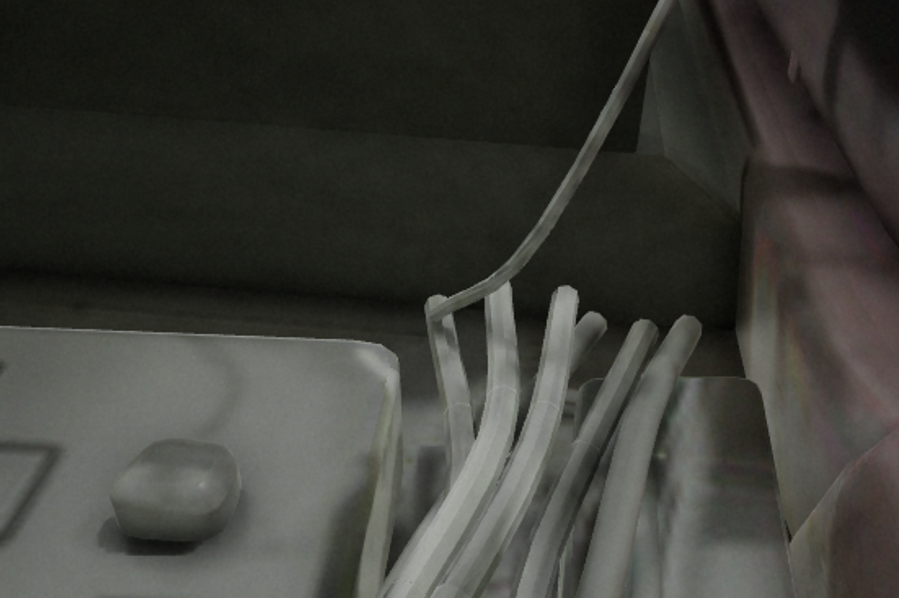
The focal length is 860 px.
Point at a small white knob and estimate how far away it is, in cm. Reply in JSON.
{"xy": [172, 476], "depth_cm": 13.2}
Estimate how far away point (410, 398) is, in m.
0.207
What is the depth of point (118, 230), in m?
0.229
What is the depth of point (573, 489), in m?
0.138
